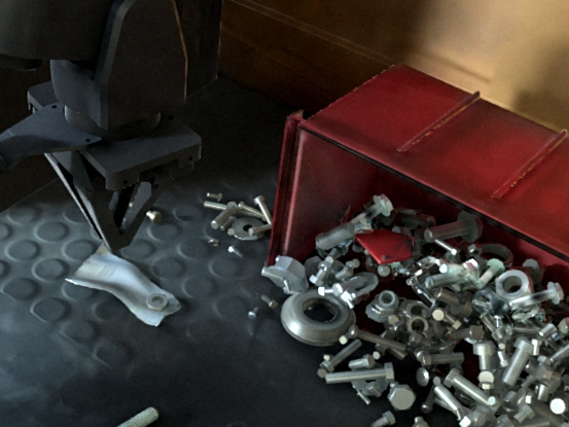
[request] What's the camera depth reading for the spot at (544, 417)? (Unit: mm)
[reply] 631
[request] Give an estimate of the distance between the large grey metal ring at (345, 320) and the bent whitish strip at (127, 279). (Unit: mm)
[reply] 153
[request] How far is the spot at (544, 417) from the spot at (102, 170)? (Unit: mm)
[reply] 307
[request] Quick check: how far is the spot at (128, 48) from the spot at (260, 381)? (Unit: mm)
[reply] 229
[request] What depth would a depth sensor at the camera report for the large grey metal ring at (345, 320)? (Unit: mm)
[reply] 674
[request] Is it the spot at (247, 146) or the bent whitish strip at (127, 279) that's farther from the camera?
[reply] spot at (247, 146)
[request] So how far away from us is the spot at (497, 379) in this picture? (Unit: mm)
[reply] 646
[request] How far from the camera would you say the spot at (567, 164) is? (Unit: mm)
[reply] 650
